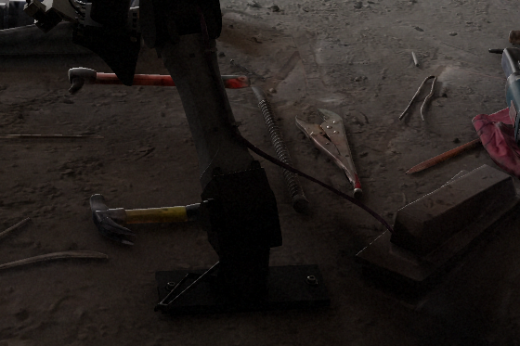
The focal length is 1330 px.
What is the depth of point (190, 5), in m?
1.683
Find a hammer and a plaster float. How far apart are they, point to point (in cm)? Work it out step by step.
Hammer: at (79, 73), depth ~ 199.7 cm
Plaster float: at (459, 207), depth ~ 173.6 cm
Difference in the image plane ~ 54.6 cm
Depth difference = 199.7 - 173.6 = 26.1 cm
Straight-line distance = sqrt(difference in the image plane**2 + depth difference**2) = sqrt(54.6**2 + 26.1**2) = 60.5 cm
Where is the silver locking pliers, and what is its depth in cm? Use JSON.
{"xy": [338, 151], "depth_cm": 194.1}
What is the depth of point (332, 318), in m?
1.619
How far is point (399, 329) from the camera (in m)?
1.604
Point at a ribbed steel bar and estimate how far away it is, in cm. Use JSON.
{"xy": [277, 141], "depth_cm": 195.3}
